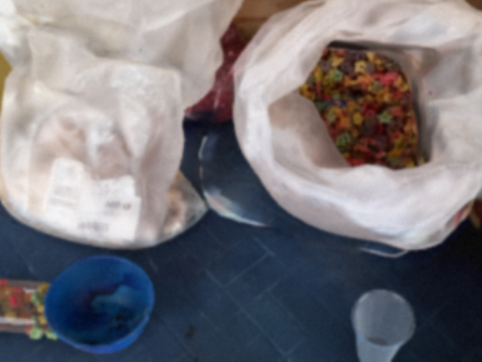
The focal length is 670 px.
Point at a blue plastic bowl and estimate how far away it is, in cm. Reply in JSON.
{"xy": [122, 300], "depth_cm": 86.2}
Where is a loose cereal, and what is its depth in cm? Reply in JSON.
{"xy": [341, 117], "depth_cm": 102.1}
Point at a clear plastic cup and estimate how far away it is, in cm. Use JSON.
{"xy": [381, 309], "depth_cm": 80.1}
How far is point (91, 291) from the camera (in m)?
0.856
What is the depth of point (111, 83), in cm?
75.9
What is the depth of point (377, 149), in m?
1.005
